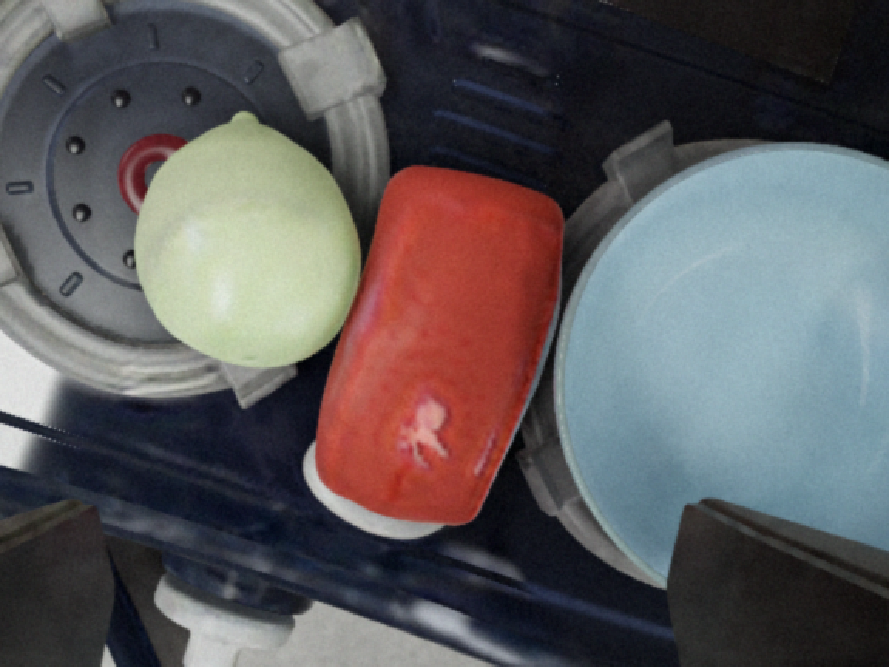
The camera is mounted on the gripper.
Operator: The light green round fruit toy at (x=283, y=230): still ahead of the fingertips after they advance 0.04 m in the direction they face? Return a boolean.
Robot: true
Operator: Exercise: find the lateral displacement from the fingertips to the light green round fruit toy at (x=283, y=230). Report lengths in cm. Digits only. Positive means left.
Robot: 1.5
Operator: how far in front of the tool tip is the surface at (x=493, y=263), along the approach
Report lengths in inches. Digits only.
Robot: 3.4
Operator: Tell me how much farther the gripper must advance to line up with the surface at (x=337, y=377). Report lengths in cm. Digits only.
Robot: 7.7
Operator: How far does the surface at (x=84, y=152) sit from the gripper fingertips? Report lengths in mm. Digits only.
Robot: 133
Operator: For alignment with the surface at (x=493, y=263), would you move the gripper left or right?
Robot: right
